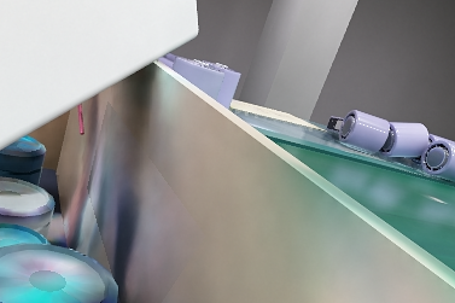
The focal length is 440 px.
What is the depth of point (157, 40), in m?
0.110
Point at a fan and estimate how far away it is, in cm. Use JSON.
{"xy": [356, 133], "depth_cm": 69.4}
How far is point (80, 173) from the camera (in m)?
0.165
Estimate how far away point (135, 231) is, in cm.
10.1
